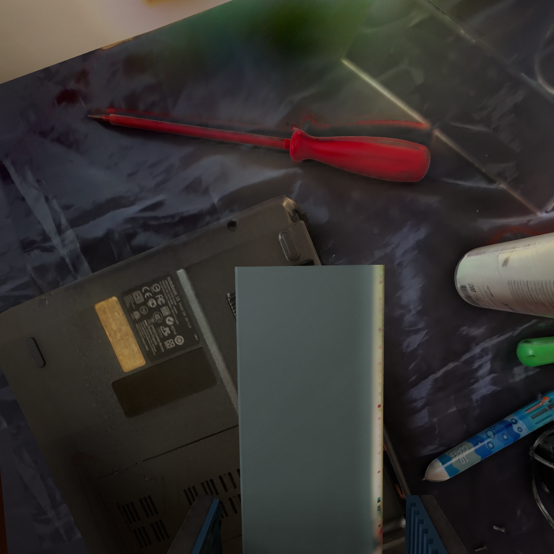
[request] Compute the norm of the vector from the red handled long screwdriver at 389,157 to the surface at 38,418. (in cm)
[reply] 31.8 cm
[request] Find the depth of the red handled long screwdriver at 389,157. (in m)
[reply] 0.251 m
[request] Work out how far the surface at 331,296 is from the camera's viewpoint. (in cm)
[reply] 10.2 cm
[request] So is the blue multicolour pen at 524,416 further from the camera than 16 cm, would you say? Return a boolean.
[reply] true
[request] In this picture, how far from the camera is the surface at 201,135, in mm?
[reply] 282 mm
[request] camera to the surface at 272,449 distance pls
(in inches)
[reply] 4.1 in
